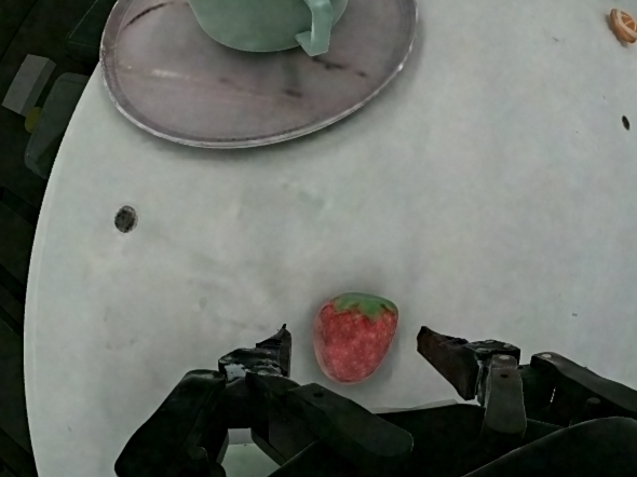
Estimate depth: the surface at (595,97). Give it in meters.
Approximately 0.22 m.

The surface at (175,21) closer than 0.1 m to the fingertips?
No.

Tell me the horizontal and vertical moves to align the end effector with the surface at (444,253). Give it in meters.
0.07 m to the right, 0.05 m up.

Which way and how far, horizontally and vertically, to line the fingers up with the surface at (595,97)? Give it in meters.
0.29 m to the right, 0.22 m up.

